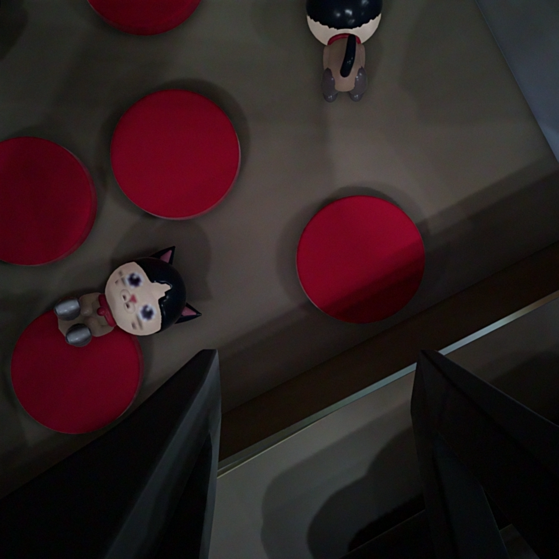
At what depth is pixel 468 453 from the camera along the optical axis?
2.92 inches

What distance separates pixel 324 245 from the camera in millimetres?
197

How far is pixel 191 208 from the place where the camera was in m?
0.196

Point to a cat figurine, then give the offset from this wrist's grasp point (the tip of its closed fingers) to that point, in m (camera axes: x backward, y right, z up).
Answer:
(341, 70), offset (-0.081, 0.013, 0.086)

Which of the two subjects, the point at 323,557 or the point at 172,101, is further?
the point at 323,557

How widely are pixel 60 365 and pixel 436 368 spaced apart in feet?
0.488

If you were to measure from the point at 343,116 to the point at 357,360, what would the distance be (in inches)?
3.45

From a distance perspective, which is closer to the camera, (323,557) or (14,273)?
(14,273)

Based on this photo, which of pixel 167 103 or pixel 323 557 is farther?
pixel 323 557

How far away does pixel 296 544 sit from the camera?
576 mm

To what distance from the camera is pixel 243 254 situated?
204mm

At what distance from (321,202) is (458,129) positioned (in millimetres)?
56

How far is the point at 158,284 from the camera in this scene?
0.183 meters

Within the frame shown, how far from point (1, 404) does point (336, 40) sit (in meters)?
0.173

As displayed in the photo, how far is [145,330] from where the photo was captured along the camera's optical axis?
18.5cm

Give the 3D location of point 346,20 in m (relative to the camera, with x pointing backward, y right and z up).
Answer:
(-0.184, 0.022, 0.084)

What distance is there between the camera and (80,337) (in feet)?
0.557

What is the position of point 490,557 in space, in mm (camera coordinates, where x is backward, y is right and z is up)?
(-80, 30, -40)
